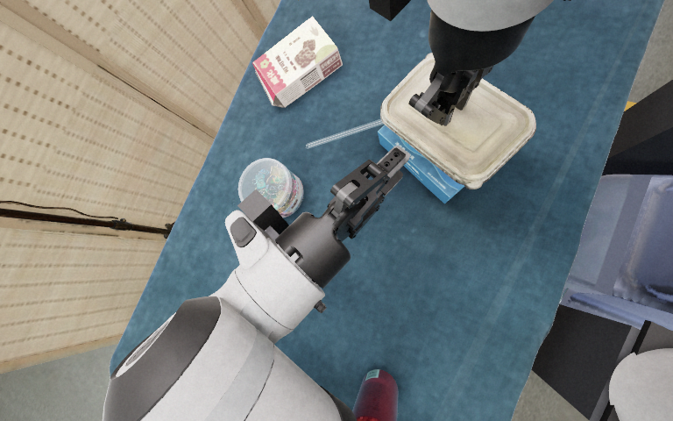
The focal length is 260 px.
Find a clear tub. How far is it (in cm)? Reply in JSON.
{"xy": [294, 203], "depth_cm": 48.0}
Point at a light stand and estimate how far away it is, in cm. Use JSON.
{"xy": [65, 219], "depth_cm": 68.5}
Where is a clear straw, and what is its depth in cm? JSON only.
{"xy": [371, 125], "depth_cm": 48.9}
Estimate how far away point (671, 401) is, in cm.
28.6
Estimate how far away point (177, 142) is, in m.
1.08
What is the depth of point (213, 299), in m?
0.21
